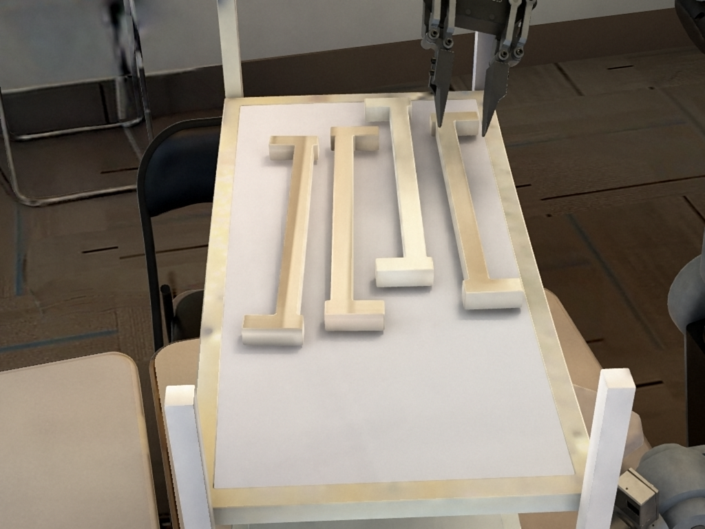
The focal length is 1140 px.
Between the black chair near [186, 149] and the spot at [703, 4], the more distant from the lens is the black chair near [186, 149].
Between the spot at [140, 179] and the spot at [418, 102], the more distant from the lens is the spot at [140, 179].
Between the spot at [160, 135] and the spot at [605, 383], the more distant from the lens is the spot at [160, 135].
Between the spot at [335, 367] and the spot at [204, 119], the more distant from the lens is the spot at [204, 119].
